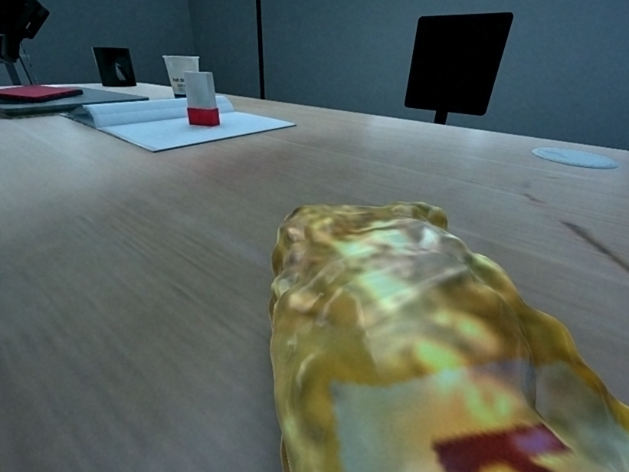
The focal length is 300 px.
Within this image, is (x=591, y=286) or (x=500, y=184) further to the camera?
(x=500, y=184)

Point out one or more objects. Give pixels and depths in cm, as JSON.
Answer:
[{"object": "rectangular stamp", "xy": [208, 113], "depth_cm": 38.7}, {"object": "open white notebook", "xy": [160, 124], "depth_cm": 40.0}, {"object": "black pen holder", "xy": [120, 68], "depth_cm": 82.6}, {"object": "office chair", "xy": [445, 82], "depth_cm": 154.3}]

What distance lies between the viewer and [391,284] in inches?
2.45

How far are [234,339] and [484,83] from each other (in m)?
1.779

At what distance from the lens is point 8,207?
0.186m

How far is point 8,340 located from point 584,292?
8.86 inches

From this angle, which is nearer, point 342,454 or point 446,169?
point 342,454

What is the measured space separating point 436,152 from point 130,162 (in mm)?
310

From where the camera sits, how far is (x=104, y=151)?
0.971ft

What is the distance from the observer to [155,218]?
180mm

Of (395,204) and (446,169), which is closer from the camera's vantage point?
(395,204)

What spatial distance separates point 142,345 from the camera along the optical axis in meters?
0.103

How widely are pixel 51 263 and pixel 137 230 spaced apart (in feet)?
0.130

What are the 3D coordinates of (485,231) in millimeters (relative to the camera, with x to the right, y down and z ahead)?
(101, -3, 179)

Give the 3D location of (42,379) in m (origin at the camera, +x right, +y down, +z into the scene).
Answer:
(-0.081, 0.043, 0.092)

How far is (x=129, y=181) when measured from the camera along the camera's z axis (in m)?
0.230

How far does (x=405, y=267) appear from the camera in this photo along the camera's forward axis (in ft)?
0.217

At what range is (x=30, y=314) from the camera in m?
0.113
